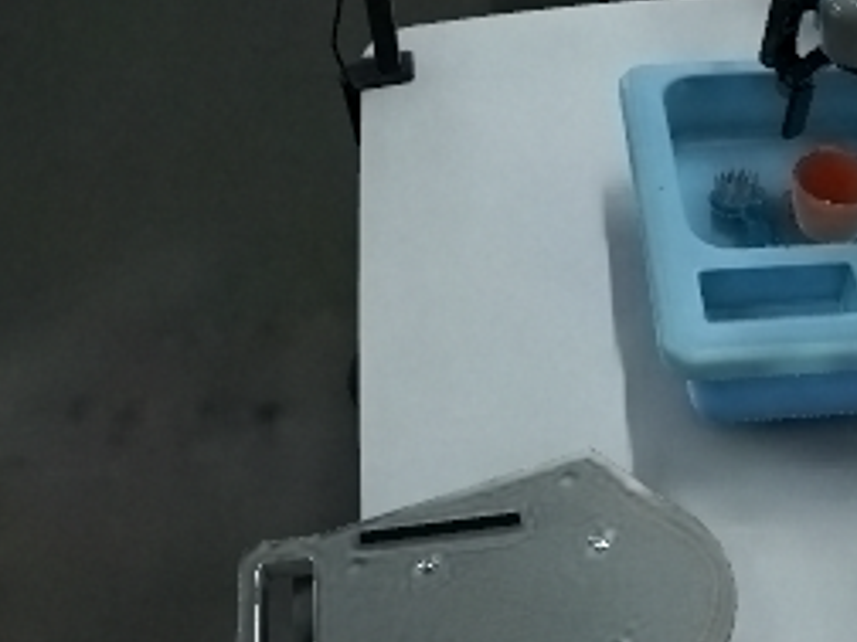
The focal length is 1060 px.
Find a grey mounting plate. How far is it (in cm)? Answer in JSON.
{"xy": [566, 585], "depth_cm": 57.5}
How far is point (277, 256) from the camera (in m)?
1.681
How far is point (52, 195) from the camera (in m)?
1.841
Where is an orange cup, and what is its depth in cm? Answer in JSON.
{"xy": [821, 212], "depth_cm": 63.9}
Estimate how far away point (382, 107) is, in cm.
84.7
